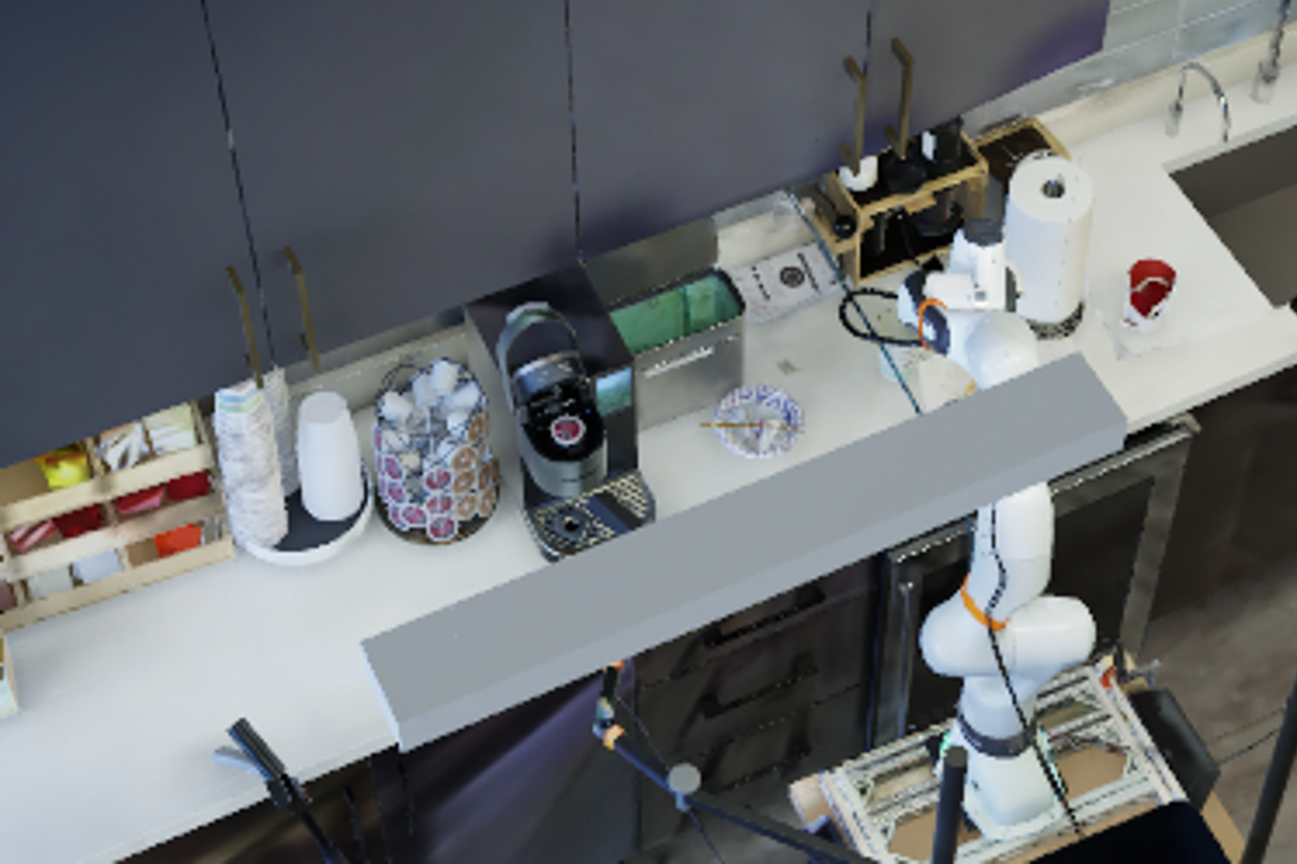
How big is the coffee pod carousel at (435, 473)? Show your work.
Actual size ≈ 29.1 cm
Edges: (431, 365), (439, 544)
Apparent size = sqrt((439 - 431)^2 + (544 - 365)^2) = 179 px
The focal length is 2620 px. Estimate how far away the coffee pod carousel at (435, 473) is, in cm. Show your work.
Depth = focal length * actual size / apparent size = 2620 * 29.1 / 179 = 425.9 cm
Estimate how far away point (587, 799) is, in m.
4.504
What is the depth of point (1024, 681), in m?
3.865
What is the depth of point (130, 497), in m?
4.030
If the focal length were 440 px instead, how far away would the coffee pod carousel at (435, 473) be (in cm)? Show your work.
Depth = focal length * actual size / apparent size = 440 * 29.1 / 179 = 71.5 cm
